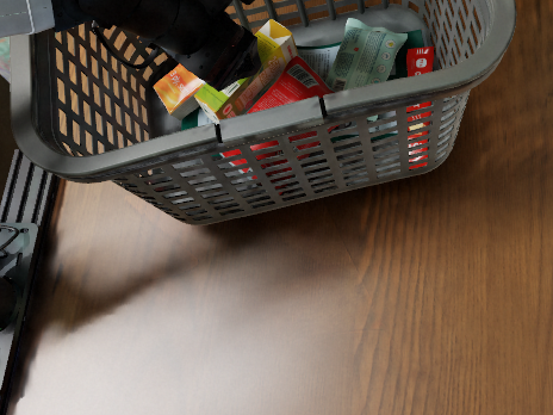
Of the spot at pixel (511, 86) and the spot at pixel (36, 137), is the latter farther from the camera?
Nope
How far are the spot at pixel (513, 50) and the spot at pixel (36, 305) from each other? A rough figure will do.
About 26 inches
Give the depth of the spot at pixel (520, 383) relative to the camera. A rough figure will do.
About 29 inches
